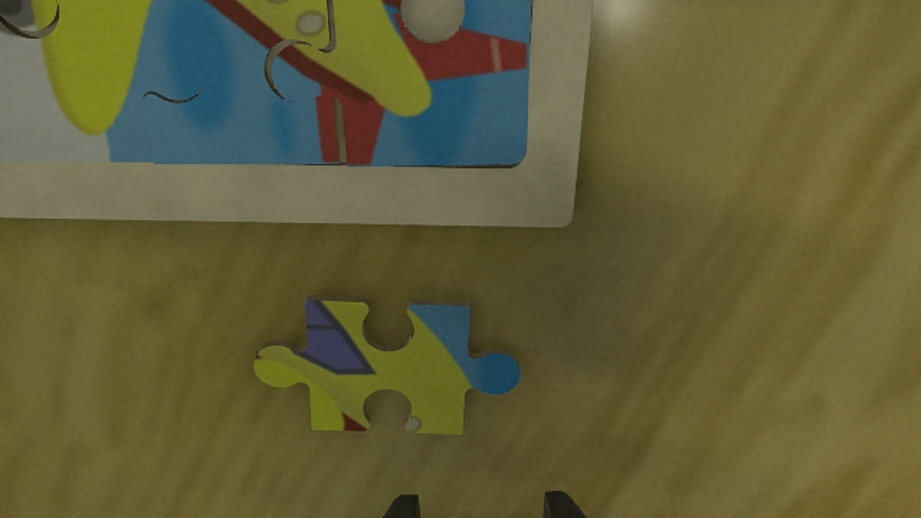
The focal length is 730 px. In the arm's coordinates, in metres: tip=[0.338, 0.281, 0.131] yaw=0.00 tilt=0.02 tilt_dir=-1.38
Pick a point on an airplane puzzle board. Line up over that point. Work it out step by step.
Airplane puzzle board: pixel (85, 193)
Spot straight below the gripper: (474, 371)
Error right in the picture ≈ -0.065 m
Error up in the picture ≈ 0.039 m
Picture right, in the arm's axes = (cos(yaw), sin(yaw)) = (cos(0.00), sin(0.00)) = (1.000, 0.000)
Picture up, in the arm's axes = (-sin(yaw), cos(yaw)) = (0.000, 1.000)
Move = error right × picture right + error up × picture up = -0.065 × (1.000, 0.000) + 0.039 × (0.000, 1.000) = (-0.065, 0.039) m
Goal = tip + move = (0.338, 0.281) + (-0.065, 0.039) = (0.273, 0.320) m
Length of the move = √((-0.065)² + 0.039²) = 0.076 m
Lined up before the move (within 0.02 m)? 0.076 ≥ 0.02, so no
